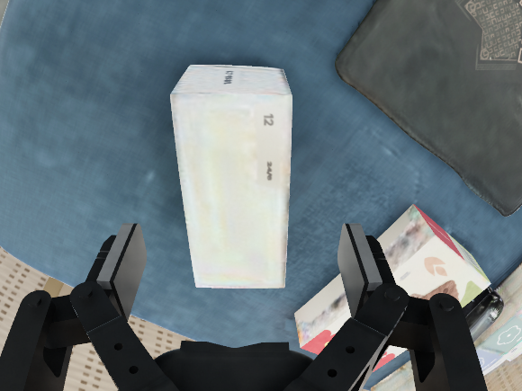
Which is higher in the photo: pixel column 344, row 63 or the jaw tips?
In the photo, pixel column 344, row 63 appears higher than the jaw tips.

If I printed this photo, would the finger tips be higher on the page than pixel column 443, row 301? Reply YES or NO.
YES.

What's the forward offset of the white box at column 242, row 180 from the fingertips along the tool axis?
0.040 m ahead.

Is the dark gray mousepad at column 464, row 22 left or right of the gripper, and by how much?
For the dark gray mousepad at column 464, row 22: 0.144 m right.

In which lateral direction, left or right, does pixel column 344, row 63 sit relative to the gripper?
The answer is right.

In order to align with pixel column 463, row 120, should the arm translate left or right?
Pixel column 463, row 120? right.

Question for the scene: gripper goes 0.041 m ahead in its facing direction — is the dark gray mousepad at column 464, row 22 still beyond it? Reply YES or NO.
YES

